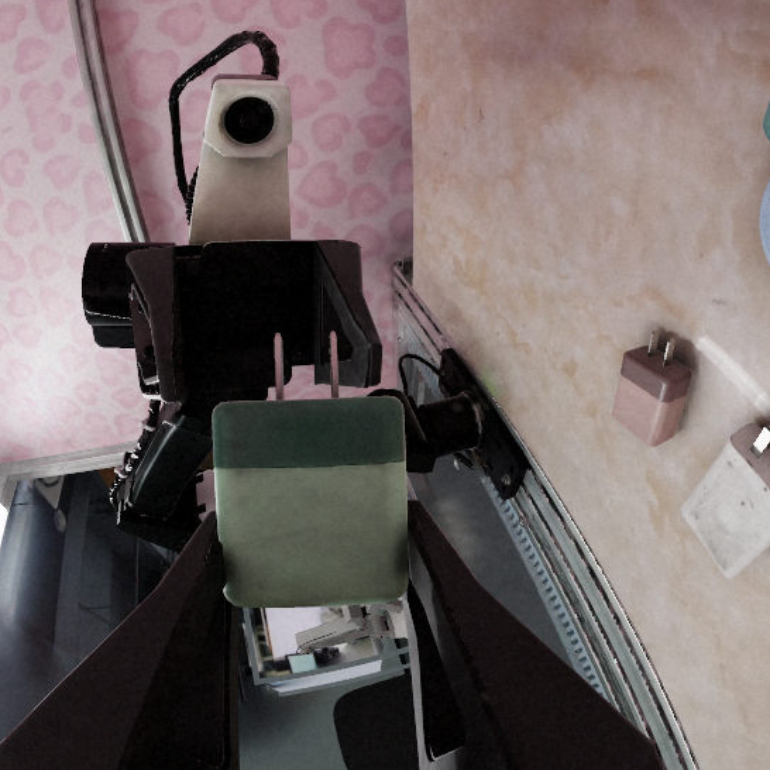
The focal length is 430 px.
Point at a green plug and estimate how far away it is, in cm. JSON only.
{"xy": [333, 536], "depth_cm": 8.1}
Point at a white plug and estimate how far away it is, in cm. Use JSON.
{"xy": [729, 526], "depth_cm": 12.8}
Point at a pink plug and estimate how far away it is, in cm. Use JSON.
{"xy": [648, 377], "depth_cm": 18.7}
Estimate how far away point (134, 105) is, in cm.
45.6
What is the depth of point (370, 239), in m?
0.661
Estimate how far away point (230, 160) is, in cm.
16.8
